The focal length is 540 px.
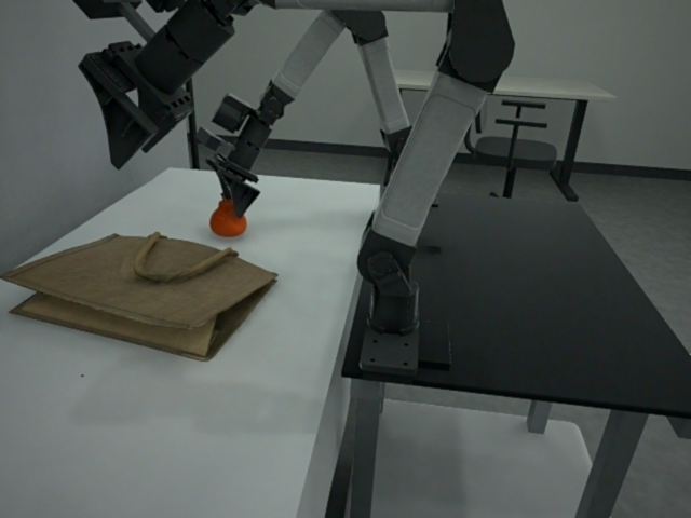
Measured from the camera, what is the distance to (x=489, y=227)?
3.767 feet

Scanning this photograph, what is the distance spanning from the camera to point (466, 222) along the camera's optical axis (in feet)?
3.82

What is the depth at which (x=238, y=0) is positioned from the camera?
1.756ft

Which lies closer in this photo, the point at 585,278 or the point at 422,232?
the point at 585,278

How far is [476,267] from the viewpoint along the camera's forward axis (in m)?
0.97

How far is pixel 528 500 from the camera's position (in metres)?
1.20

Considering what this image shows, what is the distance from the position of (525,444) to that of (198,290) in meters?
0.93

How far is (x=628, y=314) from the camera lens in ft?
2.78

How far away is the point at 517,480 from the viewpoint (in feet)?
4.10

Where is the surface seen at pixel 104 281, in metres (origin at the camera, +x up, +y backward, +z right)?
(-0.038, -0.925, -0.417)

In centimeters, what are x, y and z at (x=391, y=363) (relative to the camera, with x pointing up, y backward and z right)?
(-12.6, -64.9, 5.6)

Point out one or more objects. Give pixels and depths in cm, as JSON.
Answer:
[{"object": "orange fruit", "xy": [226, 217], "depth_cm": 118.9}, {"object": "brown bag", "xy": [216, 290], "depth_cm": 91.8}]

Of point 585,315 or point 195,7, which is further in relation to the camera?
point 585,315

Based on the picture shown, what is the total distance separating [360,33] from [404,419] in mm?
949

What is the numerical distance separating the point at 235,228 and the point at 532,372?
2.390 feet

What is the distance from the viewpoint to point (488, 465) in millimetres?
1287

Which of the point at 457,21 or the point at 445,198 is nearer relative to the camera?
the point at 457,21

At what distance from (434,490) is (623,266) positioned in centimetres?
64.0
